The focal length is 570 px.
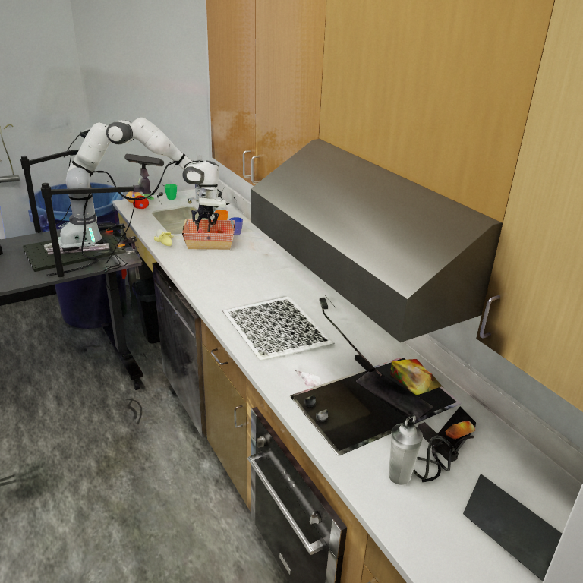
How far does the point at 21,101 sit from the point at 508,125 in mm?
3273

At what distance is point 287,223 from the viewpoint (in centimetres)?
158.9

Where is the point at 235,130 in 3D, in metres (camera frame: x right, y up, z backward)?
(-0.229, 0.661, -2.327)

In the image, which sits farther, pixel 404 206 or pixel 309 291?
pixel 309 291

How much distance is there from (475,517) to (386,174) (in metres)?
0.945

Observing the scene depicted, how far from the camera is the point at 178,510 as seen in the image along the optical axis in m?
2.562

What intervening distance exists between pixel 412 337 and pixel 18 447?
94.19 inches

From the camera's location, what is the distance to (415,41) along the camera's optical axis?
1338mm

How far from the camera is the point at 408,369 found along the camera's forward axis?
79.71 inches

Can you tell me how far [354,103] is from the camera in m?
1.594

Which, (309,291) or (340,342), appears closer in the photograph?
(340,342)

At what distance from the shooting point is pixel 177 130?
3.618m

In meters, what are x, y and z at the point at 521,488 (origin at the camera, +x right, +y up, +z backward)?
(0.654, -0.561, -1.617)

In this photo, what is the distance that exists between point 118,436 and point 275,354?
1.283m

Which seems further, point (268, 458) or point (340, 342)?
point (340, 342)

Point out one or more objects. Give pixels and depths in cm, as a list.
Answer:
- gray bottle [401,442]: 152.6 cm
- dark grey rectangular slab [489,503]: 155.9 cm
- cabinet door [231,428]: 240.8 cm
- black-and-white patterned sheet [294,331]: 225.6 cm
- oven door [310,562]: 188.6 cm

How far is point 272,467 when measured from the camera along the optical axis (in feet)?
6.584

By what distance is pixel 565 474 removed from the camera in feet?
5.470
